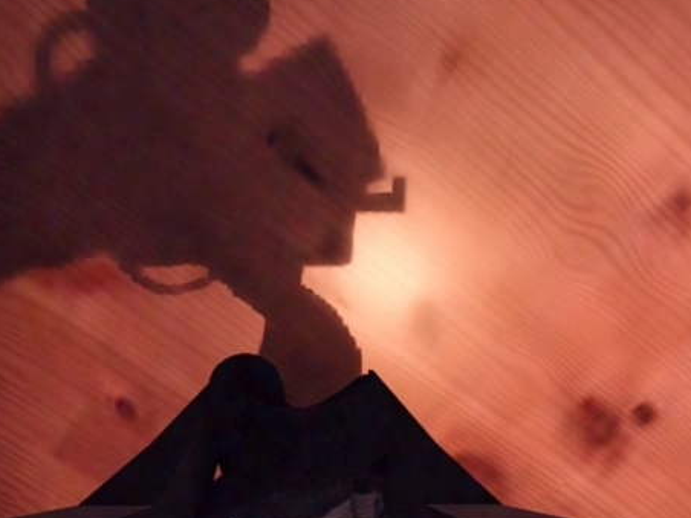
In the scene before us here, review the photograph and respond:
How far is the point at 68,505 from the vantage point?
0.313 m

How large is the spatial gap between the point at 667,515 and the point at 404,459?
0.319m

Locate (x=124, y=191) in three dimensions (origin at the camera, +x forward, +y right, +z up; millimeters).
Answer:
(271, -119, 36)

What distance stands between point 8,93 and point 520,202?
10.75 inches

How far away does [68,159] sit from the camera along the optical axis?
26.6 cm

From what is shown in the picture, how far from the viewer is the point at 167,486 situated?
0.108m

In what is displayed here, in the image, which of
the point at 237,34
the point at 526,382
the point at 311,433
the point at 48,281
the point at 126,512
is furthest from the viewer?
the point at 526,382

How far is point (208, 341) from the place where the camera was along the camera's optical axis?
29.4 cm

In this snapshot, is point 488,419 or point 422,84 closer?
point 422,84

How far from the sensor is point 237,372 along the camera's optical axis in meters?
0.152

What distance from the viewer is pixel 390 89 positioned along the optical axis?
0.884ft

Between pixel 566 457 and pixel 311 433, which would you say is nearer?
pixel 311 433

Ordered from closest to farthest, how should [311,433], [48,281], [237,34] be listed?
1. [311,433]
2. [237,34]
3. [48,281]

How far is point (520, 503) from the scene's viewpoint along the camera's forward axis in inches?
13.12

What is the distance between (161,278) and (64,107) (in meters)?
0.101

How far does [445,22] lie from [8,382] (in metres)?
0.315

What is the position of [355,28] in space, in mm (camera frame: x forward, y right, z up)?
(262, 4, 113)

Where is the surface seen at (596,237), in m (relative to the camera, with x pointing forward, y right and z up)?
(0.295, 0.137, 0.011)

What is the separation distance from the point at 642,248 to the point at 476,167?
0.106 meters

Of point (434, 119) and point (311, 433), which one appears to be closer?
point (311, 433)

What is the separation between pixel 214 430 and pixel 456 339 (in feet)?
0.648

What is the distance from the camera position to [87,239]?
27.6 centimetres

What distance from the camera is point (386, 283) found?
293mm
